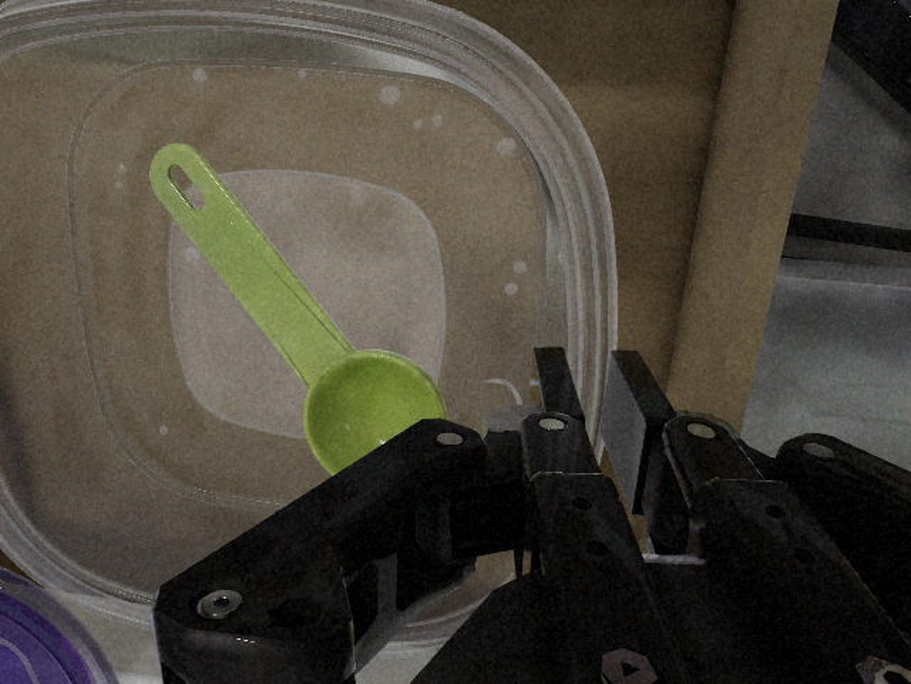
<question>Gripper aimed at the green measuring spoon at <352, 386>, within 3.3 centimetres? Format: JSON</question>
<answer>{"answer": false}</answer>
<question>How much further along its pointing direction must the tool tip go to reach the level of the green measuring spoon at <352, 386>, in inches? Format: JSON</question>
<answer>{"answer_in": 1.6}</answer>
